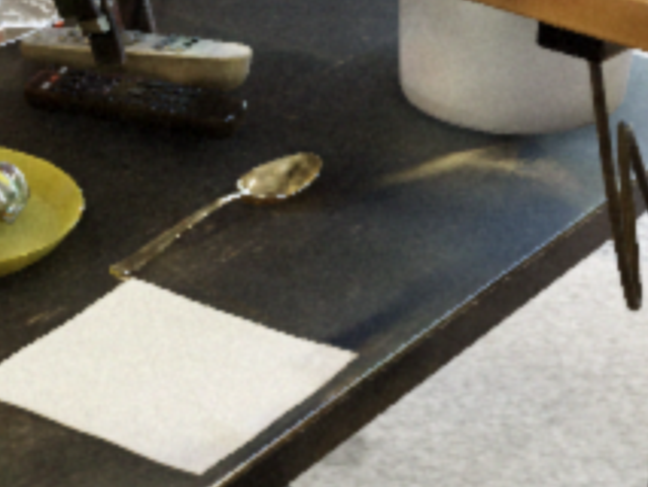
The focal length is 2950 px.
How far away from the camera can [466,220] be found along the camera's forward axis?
194.5cm

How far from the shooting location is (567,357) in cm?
259.5

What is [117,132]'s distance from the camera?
205.1 centimetres

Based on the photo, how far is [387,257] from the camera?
1.892 meters

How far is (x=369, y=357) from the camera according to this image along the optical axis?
1770 millimetres

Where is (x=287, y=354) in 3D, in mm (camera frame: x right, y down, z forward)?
(-22, 66, 1765)

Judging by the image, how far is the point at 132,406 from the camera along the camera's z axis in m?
1.702

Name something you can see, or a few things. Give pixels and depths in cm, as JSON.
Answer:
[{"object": "black remote control", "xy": [153, 98], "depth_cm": 205.8}, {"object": "white remote control", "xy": [223, 59], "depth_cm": 199.9}, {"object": "white napkin", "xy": [111, 385], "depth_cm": 172.4}]

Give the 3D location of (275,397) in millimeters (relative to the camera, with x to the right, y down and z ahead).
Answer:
(-28, 89, 1719)

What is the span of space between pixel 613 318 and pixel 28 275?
93.0 cm

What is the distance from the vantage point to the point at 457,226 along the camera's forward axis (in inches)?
76.22

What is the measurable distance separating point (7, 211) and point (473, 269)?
0.300m

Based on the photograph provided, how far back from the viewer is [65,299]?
5.976 feet
